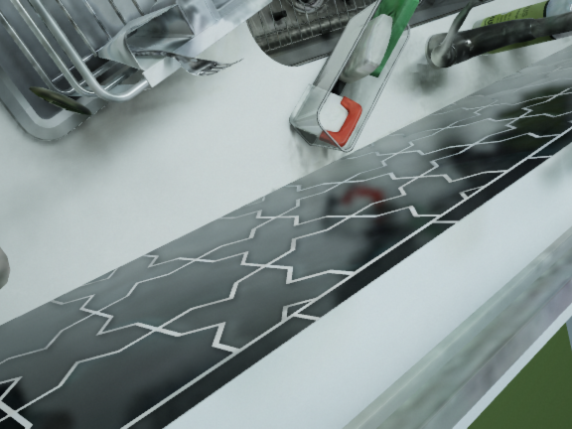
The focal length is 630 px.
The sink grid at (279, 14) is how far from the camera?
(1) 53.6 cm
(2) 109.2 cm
2
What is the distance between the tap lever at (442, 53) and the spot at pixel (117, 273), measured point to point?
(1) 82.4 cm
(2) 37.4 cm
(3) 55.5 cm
3
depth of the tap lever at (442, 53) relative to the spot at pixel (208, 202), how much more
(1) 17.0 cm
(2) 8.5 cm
1
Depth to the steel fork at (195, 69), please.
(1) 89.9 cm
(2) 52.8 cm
2
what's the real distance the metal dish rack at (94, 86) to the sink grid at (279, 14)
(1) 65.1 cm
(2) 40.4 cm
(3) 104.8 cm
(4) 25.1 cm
1
